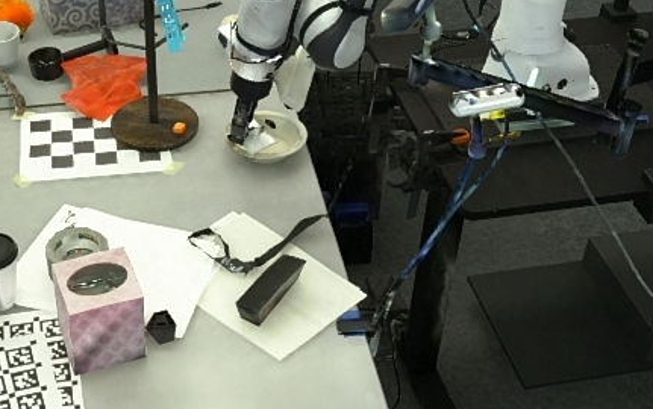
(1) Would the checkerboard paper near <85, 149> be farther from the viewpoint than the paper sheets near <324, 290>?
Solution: Yes
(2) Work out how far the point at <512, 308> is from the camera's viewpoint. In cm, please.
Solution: About 264 cm
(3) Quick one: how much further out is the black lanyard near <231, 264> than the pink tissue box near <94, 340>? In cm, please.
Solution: About 23 cm
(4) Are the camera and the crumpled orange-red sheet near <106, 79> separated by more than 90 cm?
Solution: Yes
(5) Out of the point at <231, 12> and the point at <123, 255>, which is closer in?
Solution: The point at <123, 255>
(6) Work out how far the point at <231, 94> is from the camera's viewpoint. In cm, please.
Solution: About 214 cm
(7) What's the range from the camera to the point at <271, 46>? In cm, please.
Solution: About 172 cm
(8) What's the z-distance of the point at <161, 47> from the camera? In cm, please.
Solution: About 225 cm
